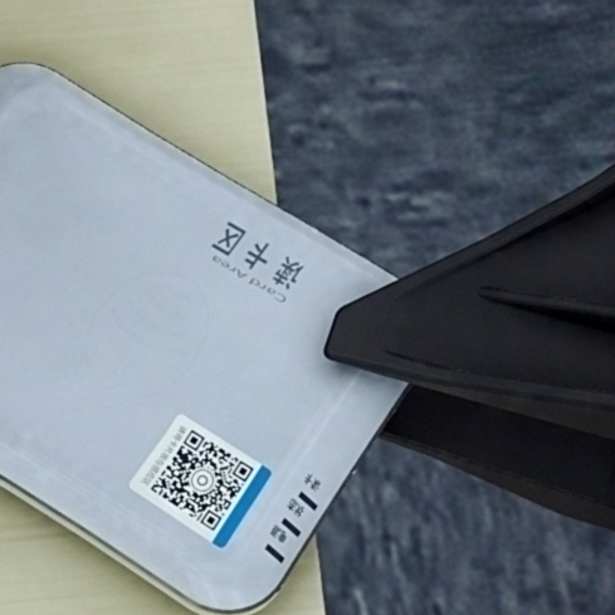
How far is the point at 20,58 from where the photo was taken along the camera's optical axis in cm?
71.7

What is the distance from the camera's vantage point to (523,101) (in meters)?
1.518

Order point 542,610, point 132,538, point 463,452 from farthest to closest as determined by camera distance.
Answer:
point 542,610 > point 463,452 > point 132,538

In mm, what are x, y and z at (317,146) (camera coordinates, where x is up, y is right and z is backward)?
(81, 5, -1502)

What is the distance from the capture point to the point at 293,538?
661 mm

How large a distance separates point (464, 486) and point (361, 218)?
14.7cm

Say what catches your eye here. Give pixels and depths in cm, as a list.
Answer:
- grey card reader (210, 424): 66.4 cm

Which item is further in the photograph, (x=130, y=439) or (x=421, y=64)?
(x=421, y=64)

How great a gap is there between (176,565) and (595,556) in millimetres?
810

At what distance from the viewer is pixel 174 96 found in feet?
2.351

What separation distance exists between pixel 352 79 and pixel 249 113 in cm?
80.2

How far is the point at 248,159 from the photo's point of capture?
0.713m

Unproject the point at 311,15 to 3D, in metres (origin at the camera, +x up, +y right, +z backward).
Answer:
(0.149, 0.002, -1.525)

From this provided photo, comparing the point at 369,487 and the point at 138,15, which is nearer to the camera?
the point at 138,15

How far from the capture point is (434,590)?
56.42 inches

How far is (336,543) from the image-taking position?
143.7cm

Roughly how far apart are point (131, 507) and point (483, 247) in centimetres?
9.8

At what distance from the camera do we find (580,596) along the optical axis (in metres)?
1.437
